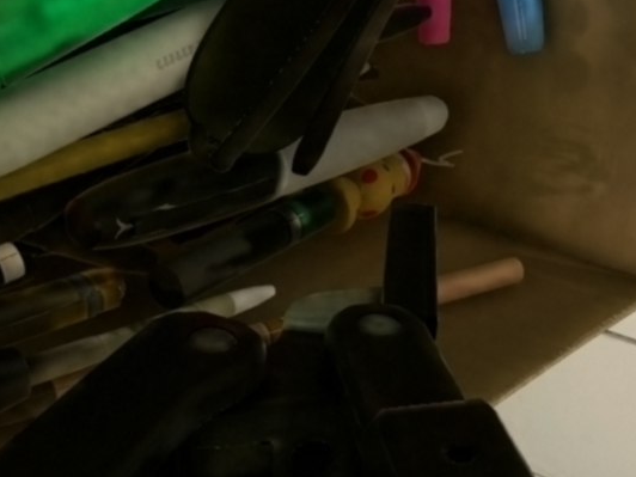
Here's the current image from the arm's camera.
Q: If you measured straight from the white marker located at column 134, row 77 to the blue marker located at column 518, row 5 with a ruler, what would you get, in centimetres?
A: 11.8
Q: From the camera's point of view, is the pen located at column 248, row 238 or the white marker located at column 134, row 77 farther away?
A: pen
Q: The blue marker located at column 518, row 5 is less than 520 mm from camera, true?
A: Yes.
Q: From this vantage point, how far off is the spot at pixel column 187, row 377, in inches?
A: 4.4
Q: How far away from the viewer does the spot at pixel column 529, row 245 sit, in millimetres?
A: 309
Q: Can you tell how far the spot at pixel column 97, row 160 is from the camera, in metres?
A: 0.214
